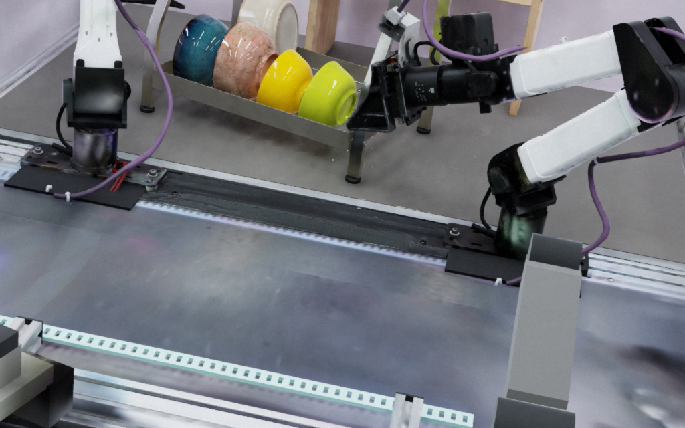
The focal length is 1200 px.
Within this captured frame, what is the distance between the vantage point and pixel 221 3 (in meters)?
2.427

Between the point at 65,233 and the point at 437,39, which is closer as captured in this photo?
the point at 65,233

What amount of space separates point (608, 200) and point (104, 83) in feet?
2.584

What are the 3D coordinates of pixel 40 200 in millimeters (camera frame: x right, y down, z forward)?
(-406, -18, 1613)

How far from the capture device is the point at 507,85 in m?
1.569

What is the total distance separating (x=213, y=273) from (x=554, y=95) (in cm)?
101.1

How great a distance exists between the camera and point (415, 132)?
2016 mm

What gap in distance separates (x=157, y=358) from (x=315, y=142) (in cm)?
69.4

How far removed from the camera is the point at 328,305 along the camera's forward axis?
4.800ft

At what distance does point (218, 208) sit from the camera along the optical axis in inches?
65.13

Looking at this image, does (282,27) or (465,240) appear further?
(282,27)

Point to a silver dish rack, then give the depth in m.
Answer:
(356, 160), 1.786 m

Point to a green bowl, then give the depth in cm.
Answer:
[336, 89], 181.3 cm

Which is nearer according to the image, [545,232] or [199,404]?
[199,404]

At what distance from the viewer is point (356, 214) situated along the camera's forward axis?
1.702 meters

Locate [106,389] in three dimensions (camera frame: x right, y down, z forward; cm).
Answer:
(-24.5, 18.2, 124.4)

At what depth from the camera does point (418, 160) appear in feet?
6.272

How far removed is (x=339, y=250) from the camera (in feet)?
5.235

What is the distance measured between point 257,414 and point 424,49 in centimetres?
129.7
